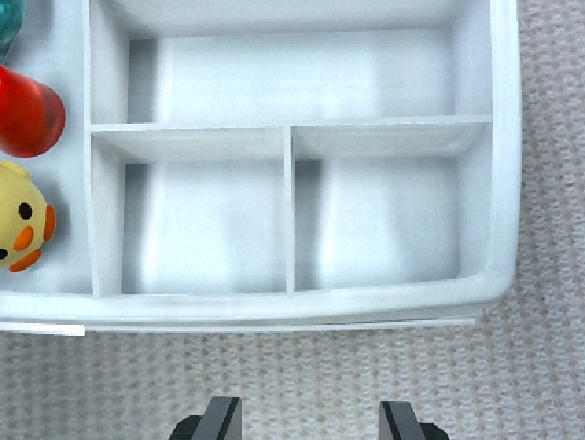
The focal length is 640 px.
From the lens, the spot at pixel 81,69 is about 0.227 m away.
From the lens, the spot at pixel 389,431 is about 0.138 m away.
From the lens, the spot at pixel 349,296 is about 0.189 m away.
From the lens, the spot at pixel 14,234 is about 0.195 m away.
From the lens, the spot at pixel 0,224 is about 0.190 m away.
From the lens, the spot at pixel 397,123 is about 0.181 m away.
